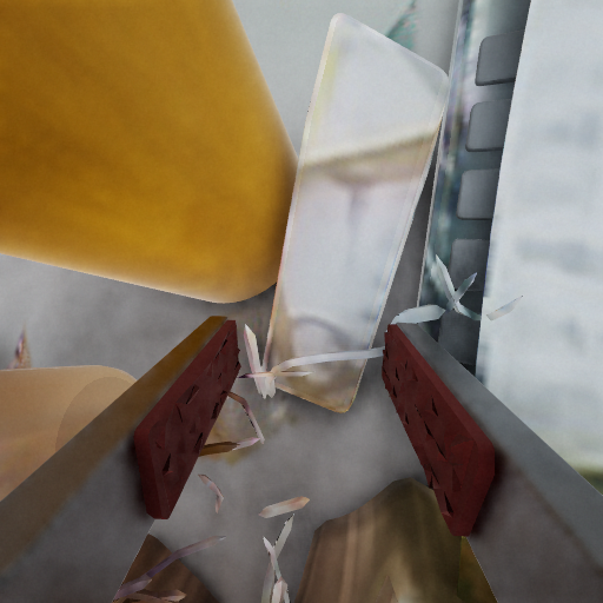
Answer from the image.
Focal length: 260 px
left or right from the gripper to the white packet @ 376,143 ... right
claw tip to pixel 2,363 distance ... 20.4 centimeters
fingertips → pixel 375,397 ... 3.3 centimeters
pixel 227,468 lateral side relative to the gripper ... left
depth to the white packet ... 6.4 centimeters
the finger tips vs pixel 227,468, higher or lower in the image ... higher
